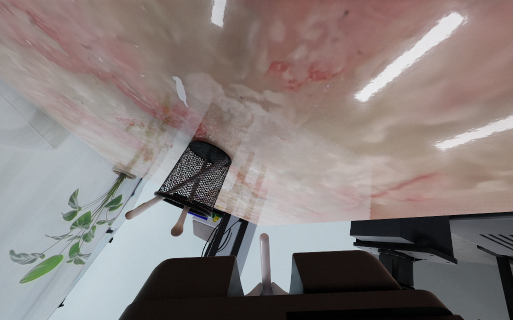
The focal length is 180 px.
up/down move to align with the black mesh holder at (x=209, y=153) (tool frame)	5.7 cm up.
fingertip-to-black mesh holder at (x=209, y=153) lateral offset	8.8 cm left.
